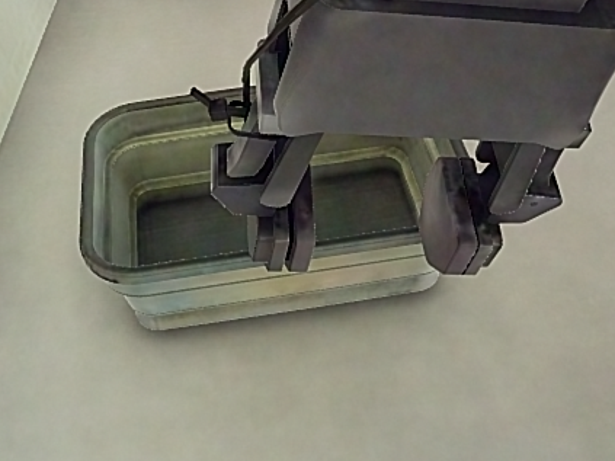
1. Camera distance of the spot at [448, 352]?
about 0.352m
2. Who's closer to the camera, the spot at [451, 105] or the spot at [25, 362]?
the spot at [451, 105]
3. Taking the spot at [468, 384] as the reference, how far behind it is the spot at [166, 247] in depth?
about 0.052m
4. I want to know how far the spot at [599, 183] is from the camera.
about 0.418m
